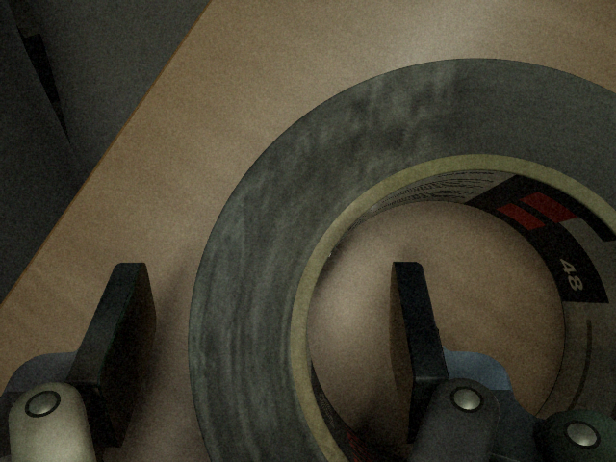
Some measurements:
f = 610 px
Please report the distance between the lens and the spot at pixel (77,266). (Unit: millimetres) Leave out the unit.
183
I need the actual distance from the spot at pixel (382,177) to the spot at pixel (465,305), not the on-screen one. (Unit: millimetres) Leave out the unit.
65
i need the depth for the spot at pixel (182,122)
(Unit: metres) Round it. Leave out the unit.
0.19
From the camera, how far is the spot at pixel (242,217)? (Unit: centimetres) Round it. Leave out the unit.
13
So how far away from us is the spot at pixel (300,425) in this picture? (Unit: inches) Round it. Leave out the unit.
5
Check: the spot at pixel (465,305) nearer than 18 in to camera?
Yes.
